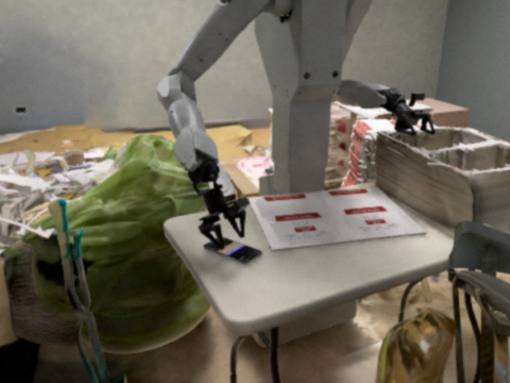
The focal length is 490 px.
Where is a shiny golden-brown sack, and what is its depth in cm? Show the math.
Location: (428, 349)
Edge pixels: (382, 342), (450, 351)
Size in pixels = sqrt((450 - 382)^2 + (351 - 342)^2) = 69 px
Real size: about 18.1 cm
Depth = focal length * real size / size in pixels = 490 * 18.1 / 69 = 128.5 cm
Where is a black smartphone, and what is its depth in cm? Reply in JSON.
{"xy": [230, 250], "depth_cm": 139.8}
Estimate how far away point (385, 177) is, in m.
1.88
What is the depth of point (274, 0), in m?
1.67
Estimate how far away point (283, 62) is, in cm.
180.8
